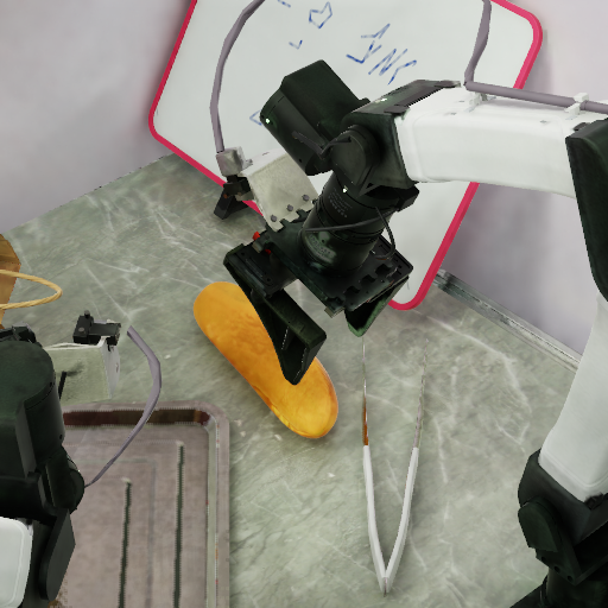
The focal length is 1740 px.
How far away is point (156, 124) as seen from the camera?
1.895 metres

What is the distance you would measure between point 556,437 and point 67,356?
354 mm

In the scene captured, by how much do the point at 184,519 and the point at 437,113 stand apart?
453 mm

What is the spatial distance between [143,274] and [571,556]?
621mm

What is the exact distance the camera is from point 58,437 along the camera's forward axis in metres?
1.107

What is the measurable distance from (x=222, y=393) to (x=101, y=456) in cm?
13.4

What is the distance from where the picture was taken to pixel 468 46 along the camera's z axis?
1.619 meters

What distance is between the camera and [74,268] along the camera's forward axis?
1.747 metres

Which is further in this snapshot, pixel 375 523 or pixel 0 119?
pixel 0 119

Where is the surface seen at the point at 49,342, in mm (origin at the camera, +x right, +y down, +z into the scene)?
(-243, 37, 1657)

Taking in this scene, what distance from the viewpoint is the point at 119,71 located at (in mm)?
1848

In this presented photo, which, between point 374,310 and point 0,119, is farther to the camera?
point 0,119

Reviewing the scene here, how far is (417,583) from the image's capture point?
1.412 m

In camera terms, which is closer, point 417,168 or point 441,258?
point 417,168

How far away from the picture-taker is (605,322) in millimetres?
1154

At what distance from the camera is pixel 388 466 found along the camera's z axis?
1520 millimetres

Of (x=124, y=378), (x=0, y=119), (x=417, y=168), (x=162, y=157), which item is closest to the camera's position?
(x=417, y=168)

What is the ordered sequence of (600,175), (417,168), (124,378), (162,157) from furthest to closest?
(162,157), (124,378), (417,168), (600,175)

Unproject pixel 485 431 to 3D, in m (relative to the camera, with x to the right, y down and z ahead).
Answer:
(0.162, 0.114, 1.553)

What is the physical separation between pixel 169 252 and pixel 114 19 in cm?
25.4

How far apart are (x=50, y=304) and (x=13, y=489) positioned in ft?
2.054

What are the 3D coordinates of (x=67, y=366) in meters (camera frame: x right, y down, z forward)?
(-0.166, 0.044, 1.217)

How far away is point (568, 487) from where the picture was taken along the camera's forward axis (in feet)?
4.125
